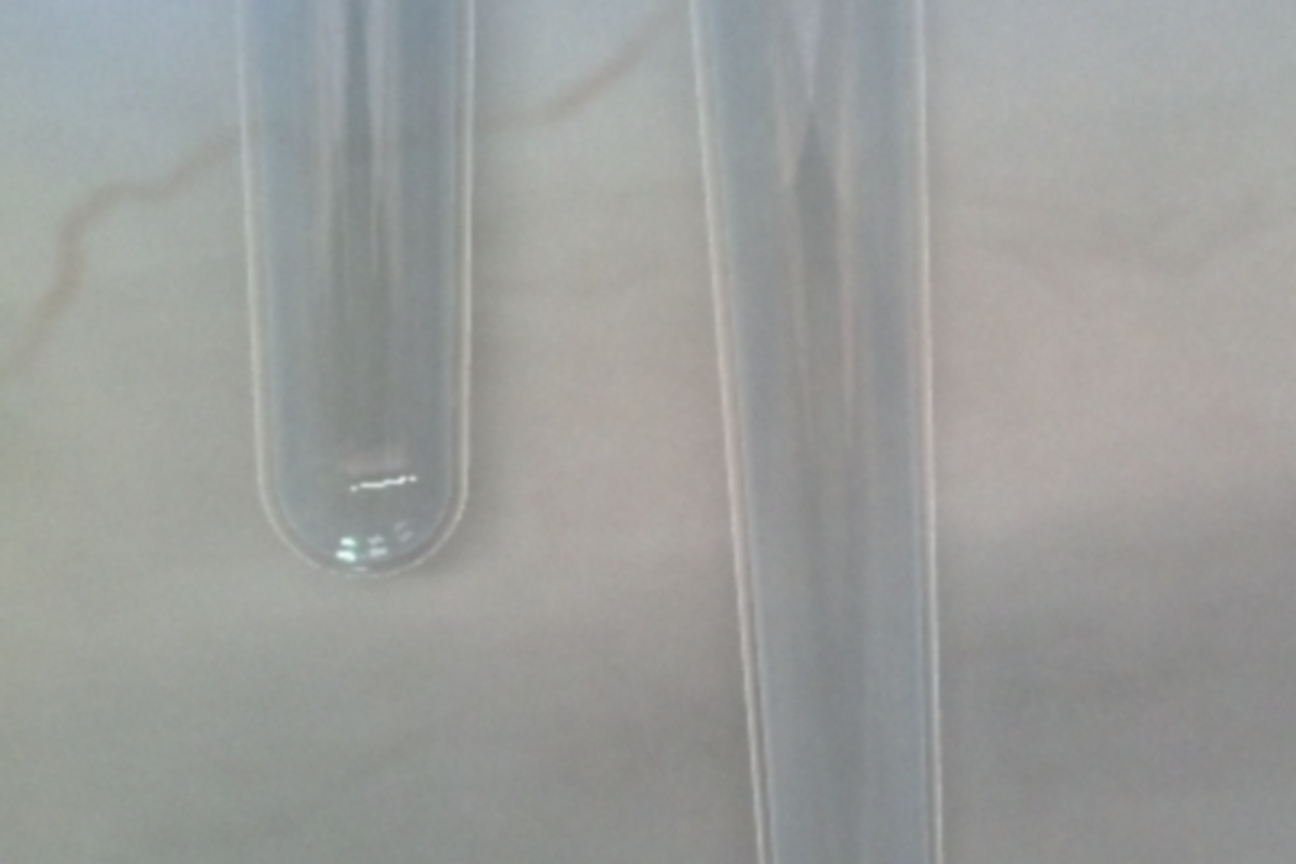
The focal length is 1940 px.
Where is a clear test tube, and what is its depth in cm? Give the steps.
Pixel: (810, 456)
Edges: (731, 517), (934, 502)
Size in pixels = √((934 − 731)² + (517 − 502)²) = 204 px
Physical size ≈ 1.3 cm
Depth = focal length × physical size ÷ size in pixels = 1940 × 1.3 ÷ 204 = 12.4 cm
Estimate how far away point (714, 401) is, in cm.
13.2
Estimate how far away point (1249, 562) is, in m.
0.138
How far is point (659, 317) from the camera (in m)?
0.129
